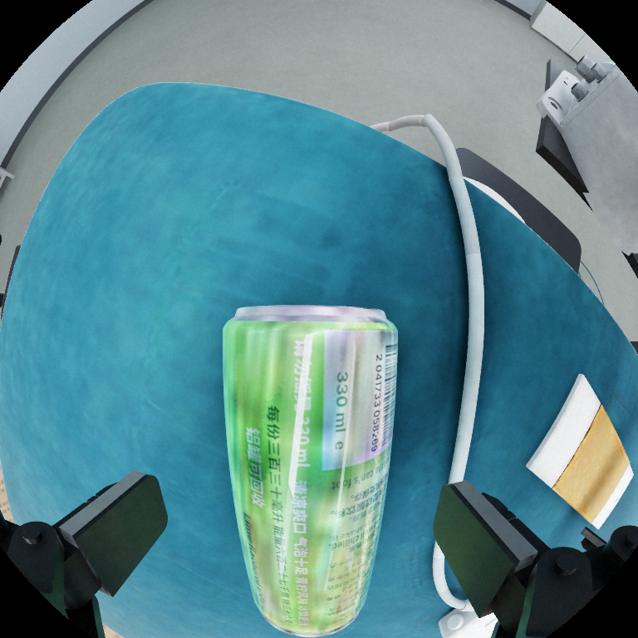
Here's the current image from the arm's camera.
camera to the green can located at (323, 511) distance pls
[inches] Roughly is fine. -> 2
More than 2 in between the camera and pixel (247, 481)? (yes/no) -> Yes
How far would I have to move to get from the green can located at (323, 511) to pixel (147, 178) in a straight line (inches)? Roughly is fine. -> 7
